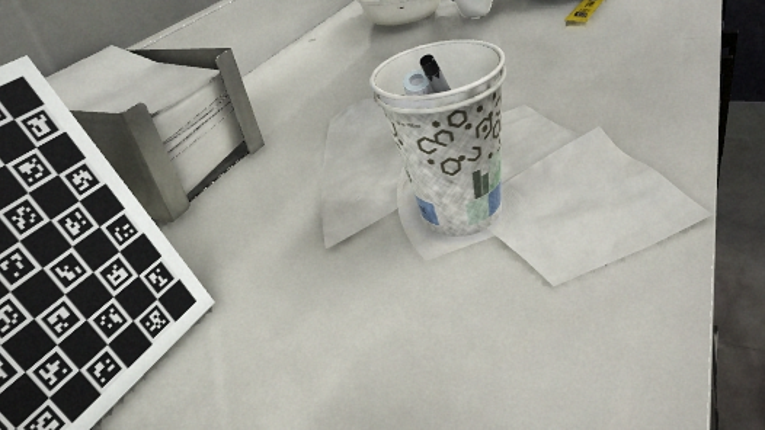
Ignore everything else; how wide is the white napkin seen at <573, 192>? [millimetres] Format: JSON -> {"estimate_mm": 123}
What is the true 3D distance from the paper cup seen at <464, 80> to the paper cups seen at <444, 167>? [millimetres] Format: JSON -> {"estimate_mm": 78}
